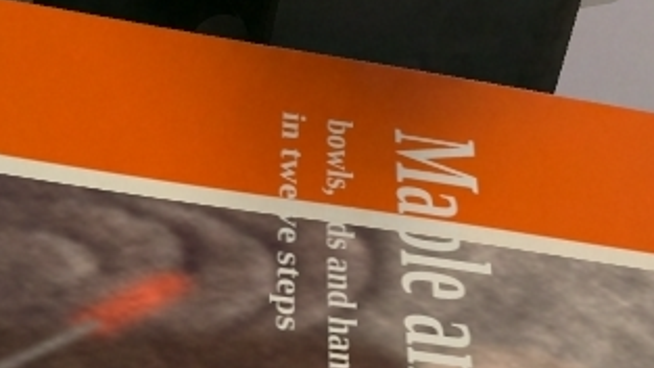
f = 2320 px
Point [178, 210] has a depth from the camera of 248 millimeters.
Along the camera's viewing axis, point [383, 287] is 242 millimeters out.
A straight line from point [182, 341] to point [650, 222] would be 64 millimeters long.
